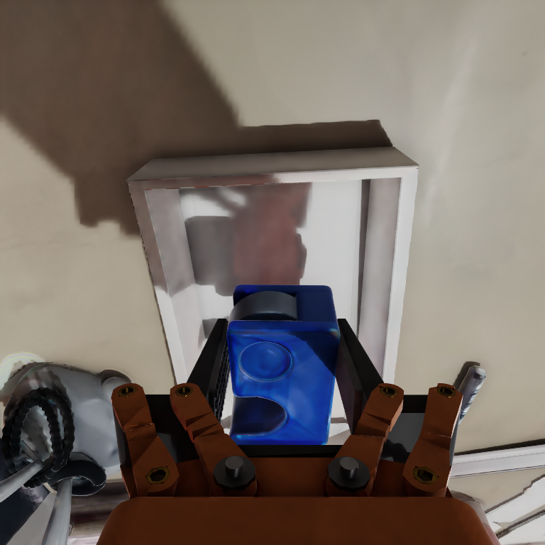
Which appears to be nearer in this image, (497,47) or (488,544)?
(488,544)

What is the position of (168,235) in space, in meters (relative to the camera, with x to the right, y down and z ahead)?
(-0.053, -0.019, 0.210)

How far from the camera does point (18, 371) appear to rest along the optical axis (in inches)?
11.55

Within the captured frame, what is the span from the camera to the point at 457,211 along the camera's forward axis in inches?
9.05

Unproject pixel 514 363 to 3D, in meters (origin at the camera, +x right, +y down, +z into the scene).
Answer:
(0.171, 0.064, 0.293)

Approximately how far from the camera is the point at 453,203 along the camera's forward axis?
227mm

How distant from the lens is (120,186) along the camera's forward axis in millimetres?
221

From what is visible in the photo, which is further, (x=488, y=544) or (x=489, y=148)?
(x=489, y=148)

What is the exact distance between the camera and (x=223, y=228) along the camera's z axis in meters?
0.233

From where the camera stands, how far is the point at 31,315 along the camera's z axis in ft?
0.875

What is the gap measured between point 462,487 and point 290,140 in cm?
35.0

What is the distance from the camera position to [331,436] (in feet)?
1.070

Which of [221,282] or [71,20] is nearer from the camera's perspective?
[71,20]

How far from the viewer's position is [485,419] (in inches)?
12.79

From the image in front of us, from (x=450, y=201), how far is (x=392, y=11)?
0.098 meters

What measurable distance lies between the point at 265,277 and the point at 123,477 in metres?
0.137

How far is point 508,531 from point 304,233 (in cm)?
39.8
